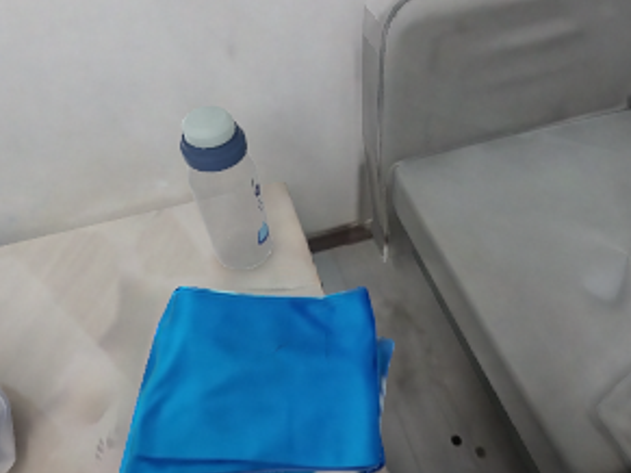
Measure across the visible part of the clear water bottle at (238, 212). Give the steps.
Physical size ~ 7.7 cm
Endpoints: (203, 221), (264, 206)
Apparent size = sqrt((264 - 203)**2 + (221 - 206)**2) = 63 px
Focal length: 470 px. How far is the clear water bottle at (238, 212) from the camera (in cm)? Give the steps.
Depth = focal length * physical size / apparent size = 470 * 7.7 / 63 = 57.4 cm
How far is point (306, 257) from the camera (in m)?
0.68
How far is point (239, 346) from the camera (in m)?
0.50
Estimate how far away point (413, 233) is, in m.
0.89
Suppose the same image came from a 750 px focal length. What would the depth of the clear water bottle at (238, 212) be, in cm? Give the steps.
Depth = focal length * physical size / apparent size = 750 * 7.7 / 63 = 91.7 cm
